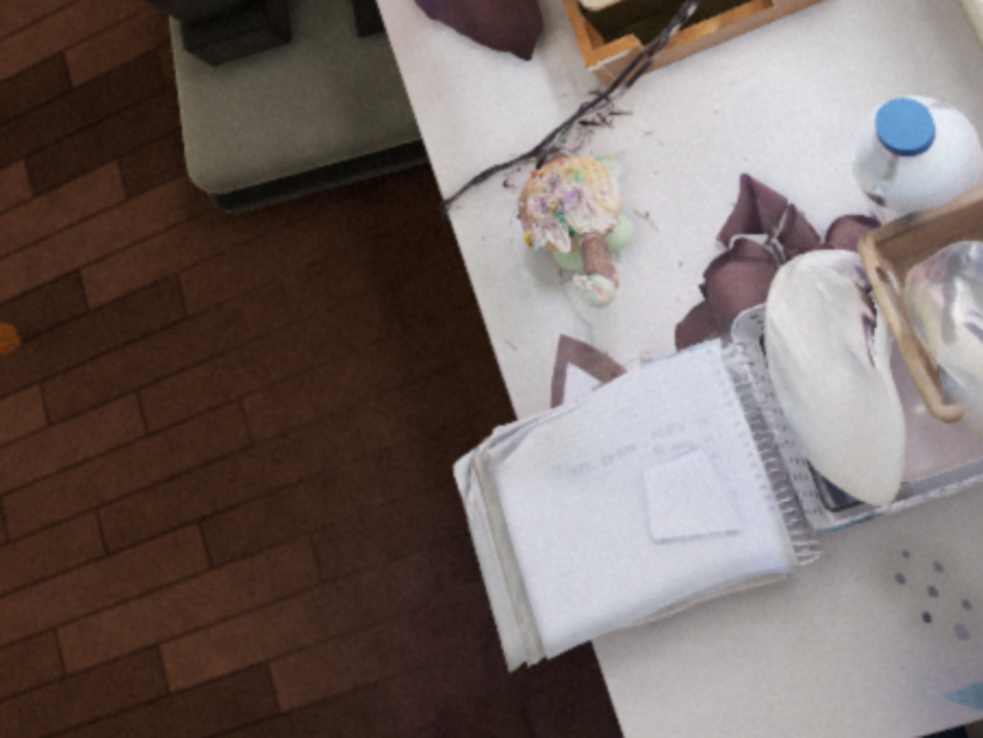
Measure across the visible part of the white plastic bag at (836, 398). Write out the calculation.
Real size: about 17.0 cm
Endpoints: (817, 250), (849, 494)
Size in the image = sqrt((849 - 817)^2 + (494 - 250)^2) = 246 px
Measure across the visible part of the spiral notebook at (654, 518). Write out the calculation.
Real size: about 17.1 cm
Endpoints: (607, 384), (683, 600)
Size in the image = sqrt((683 - 607)^2 + (600 - 384)^2) = 229 px
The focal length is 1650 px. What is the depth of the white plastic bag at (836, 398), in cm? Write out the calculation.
Distance from the camera = focal length * real size / size in the image = 1650 * 17.0 / 246 = 114.0 cm
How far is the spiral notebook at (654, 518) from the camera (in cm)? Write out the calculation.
Distance from the camera = focal length * real size / size in the image = 1650 * 17.1 / 229 = 123.2 cm
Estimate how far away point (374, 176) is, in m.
2.311
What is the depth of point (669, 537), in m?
1.240
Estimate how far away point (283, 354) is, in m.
2.306
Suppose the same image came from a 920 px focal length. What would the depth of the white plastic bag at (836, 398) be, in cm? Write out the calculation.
Distance from the camera = focal length * real size / size in the image = 920 * 17.0 / 246 = 63.6 cm
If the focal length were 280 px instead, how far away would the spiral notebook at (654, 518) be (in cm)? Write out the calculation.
Distance from the camera = focal length * real size / size in the image = 280 * 17.1 / 229 = 20.9 cm
